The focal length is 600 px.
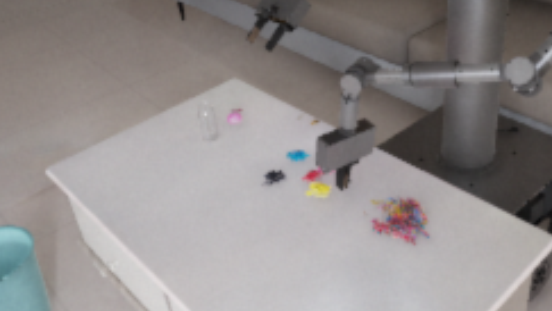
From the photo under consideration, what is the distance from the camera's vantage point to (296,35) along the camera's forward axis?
9.187 ft

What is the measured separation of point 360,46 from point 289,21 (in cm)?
87.2

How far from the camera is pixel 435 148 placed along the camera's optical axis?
187.9cm

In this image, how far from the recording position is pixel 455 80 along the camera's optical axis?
1.220m

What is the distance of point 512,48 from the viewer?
2.040 m

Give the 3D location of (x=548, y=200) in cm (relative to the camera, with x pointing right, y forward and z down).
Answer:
(84.8, 182.3, 13.9)

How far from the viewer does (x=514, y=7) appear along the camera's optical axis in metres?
2.316

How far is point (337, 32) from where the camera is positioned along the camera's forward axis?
2520mm

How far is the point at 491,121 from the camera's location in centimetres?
167.7

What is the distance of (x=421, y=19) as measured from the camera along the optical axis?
232.1cm

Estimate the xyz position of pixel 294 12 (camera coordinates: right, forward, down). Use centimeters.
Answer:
(5.2, 162.8, -39.8)

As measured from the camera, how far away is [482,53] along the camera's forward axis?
153.5 centimetres

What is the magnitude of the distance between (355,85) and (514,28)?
1.157m

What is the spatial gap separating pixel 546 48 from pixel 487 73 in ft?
0.430

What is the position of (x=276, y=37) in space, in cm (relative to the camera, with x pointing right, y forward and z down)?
(0.2, 165.8, -33.3)
